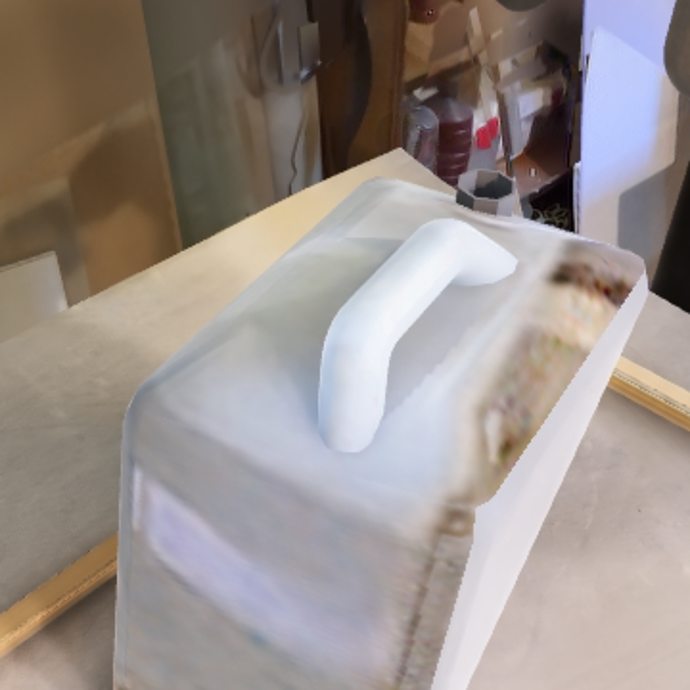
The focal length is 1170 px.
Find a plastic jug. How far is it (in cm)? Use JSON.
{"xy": [273, 493], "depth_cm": 39.4}
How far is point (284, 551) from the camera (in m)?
0.409
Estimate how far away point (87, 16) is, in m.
1.287
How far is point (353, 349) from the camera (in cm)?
37.2
